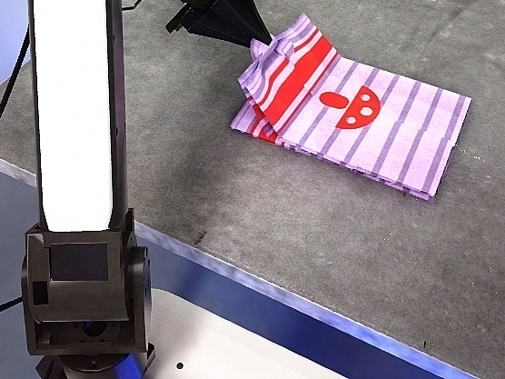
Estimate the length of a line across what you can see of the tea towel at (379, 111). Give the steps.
True size ≈ 23.6 cm
Opposite edges: (250, 64), (457, 140)
Size in the image = √((457 − 250)² + (140 − 64)²) = 221 px
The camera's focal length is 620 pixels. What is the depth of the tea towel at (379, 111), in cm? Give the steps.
Distance = focal length × true size ÷ size in the image = 620 × 23.6 ÷ 221 = 66.2 cm
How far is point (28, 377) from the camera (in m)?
1.24
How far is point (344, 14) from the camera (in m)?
0.85
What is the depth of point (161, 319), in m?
0.53
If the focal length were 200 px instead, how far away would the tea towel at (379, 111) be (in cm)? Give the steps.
Distance = focal length × true size ÷ size in the image = 200 × 23.6 ÷ 221 = 21.4 cm
